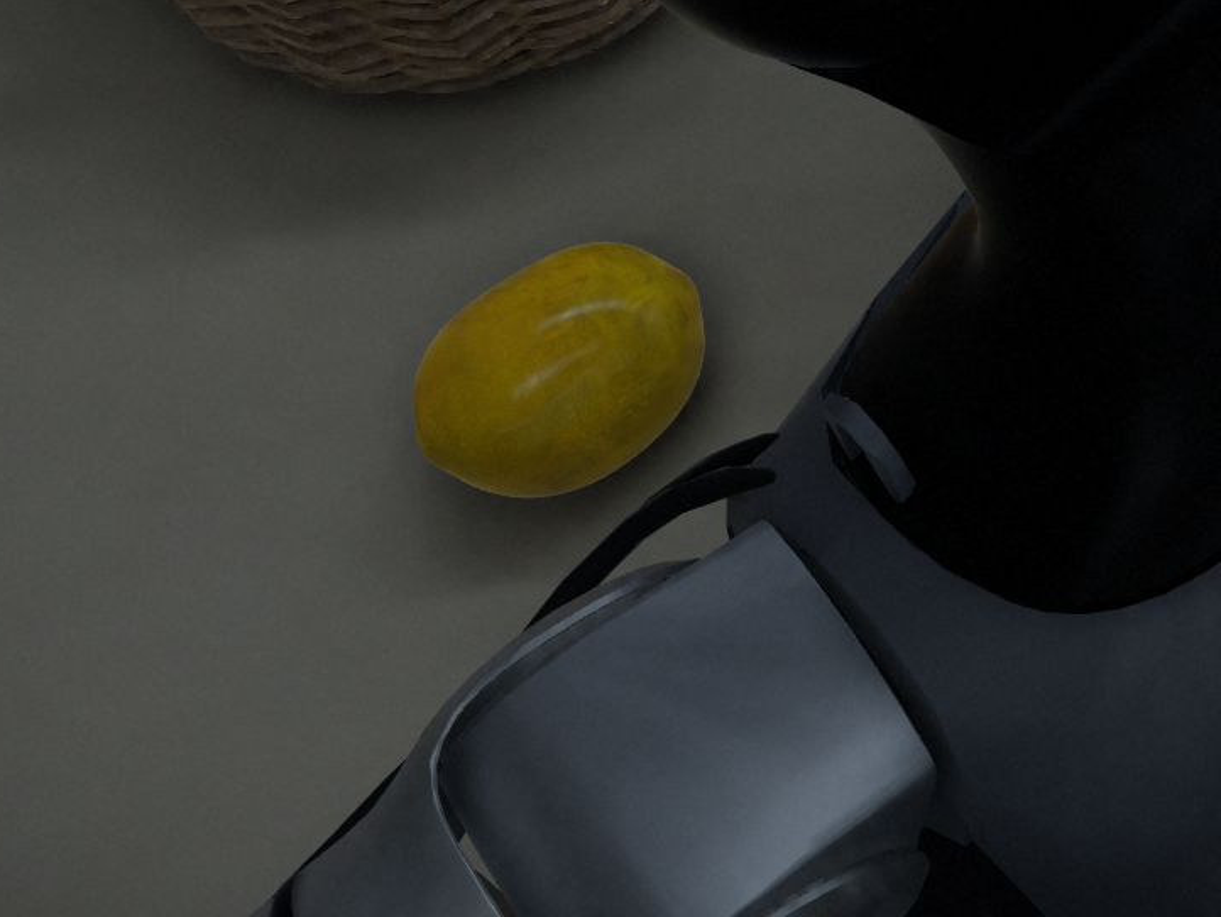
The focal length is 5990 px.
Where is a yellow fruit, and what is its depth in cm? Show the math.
Pixel: (542, 354)
Opposite edges: (429, 461), (694, 284)
Apparent span = √((694 − 429)² + (461 − 284)²) = 319 px
Real span ≈ 7.6 cm
Depth = focal length × real span ÷ apparent span = 5990 × 7.6 ÷ 319 = 142.7 cm
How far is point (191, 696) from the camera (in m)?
1.467
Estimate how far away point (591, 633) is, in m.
1.091
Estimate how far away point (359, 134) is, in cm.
152.4
